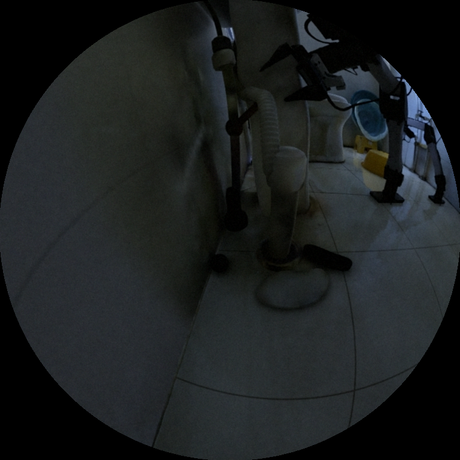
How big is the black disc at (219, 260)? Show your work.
Physical size ≈ 4.1 cm
Endpoints: (219, 253), (219, 272)
Size in the image = 272 − 253 = 19 px
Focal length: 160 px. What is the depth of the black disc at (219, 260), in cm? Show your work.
Distance = focal length × physical size / size in the image = 160 × 4.1 / 19 = 34.5 cm
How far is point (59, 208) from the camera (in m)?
0.065
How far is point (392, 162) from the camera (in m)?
0.311
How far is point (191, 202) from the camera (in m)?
0.264
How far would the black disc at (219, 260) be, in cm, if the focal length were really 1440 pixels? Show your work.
Distance = focal length × physical size / size in the image = 1440 × 4.1 / 19 = 310.7 cm
